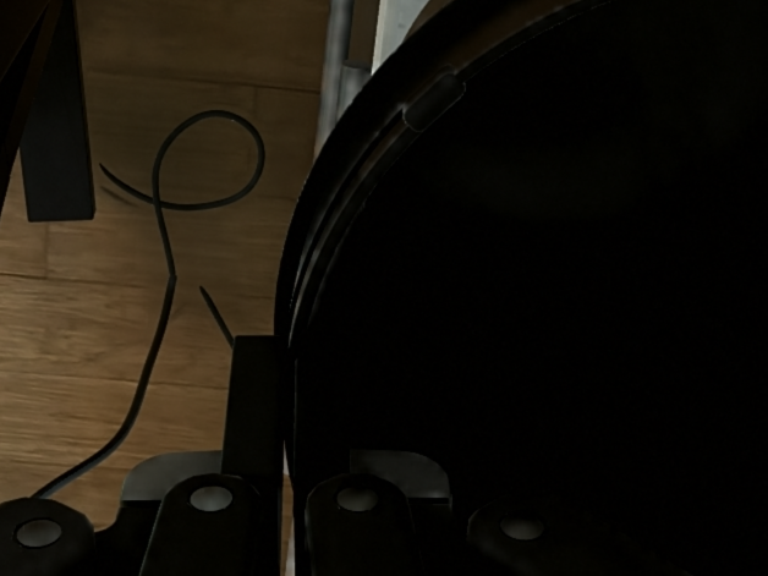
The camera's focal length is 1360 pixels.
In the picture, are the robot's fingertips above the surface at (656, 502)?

yes

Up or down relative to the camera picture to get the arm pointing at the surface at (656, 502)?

down

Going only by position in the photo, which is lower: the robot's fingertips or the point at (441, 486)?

the point at (441, 486)

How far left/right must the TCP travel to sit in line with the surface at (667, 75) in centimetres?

right: 7.5

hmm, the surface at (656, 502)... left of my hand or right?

right

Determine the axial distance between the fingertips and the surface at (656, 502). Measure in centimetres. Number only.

5.4

